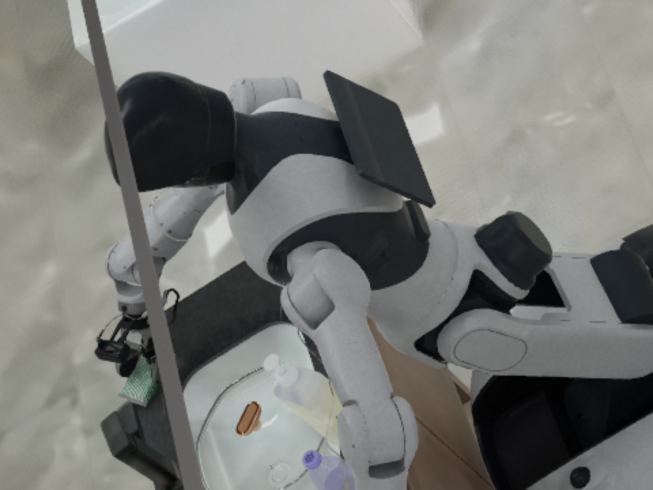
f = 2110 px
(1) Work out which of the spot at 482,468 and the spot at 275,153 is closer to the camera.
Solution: The spot at 275,153
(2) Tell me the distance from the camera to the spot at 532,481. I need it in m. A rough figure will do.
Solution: 4.4 meters
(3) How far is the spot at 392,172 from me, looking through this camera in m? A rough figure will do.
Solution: 3.6 meters
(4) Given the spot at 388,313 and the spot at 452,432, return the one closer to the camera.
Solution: The spot at 388,313
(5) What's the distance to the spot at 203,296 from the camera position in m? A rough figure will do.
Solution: 4.4 meters
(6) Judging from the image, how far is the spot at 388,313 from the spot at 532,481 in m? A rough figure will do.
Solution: 0.7 meters
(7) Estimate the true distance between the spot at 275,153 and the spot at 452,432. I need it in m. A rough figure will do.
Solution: 1.2 meters
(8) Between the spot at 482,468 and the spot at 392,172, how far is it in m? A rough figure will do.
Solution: 1.2 meters
